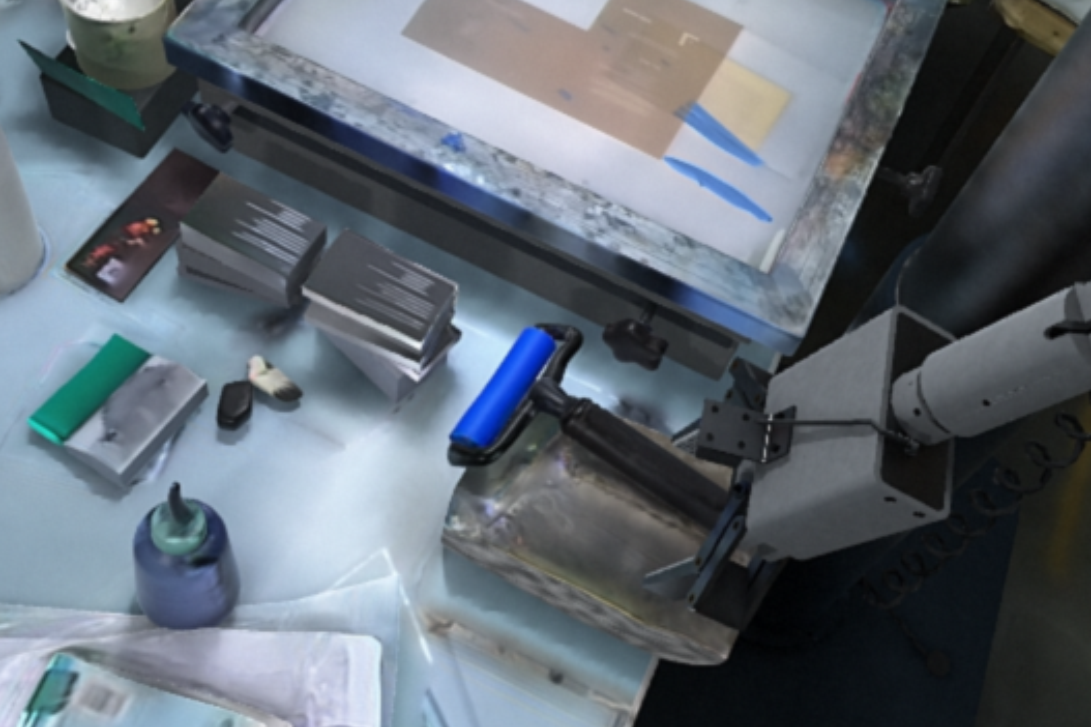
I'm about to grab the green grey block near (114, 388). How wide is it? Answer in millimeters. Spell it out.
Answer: Ninety millimetres.
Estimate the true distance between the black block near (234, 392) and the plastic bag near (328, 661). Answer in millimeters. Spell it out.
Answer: Two hundred two millimetres.
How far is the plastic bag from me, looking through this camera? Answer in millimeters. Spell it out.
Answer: Seven hundred eighty-five millimetres.
